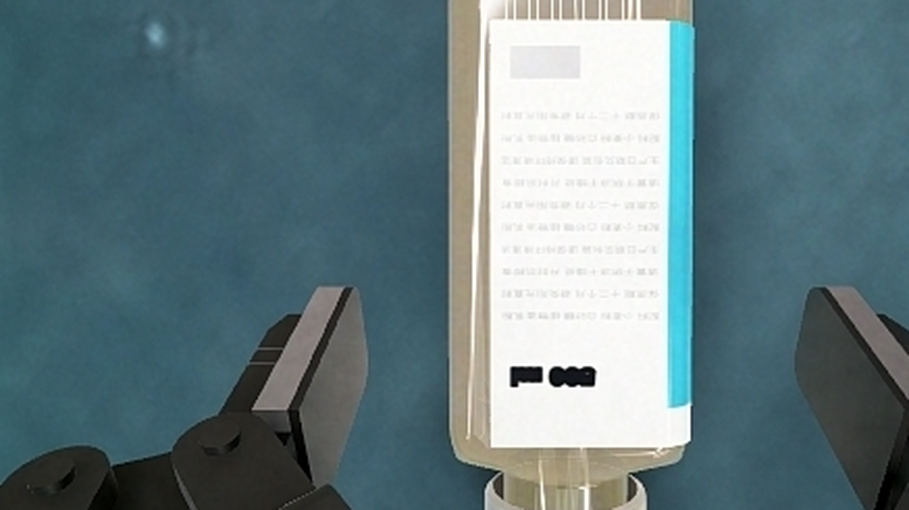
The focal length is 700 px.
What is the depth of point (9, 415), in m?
0.22
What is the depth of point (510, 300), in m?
0.16
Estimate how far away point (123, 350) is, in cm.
21.6
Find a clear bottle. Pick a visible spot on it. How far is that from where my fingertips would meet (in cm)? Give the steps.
Where the fingertips would meet: pixel (580, 310), depth ≈ 14.2 cm
Clear bottle: pixel (581, 61), depth ≈ 15.9 cm
Forward = object depth − fingertip depth = 15.9 − 14.2 = 1.7 cm
Right of the fingertips ≈ 0.1 cm
Down from the fingertips ≈ -5.5 cm
Total distance = √(forward² + right² + down²) = √(1.7² + 0.1² + (-5.5)²) = 5.8 cm
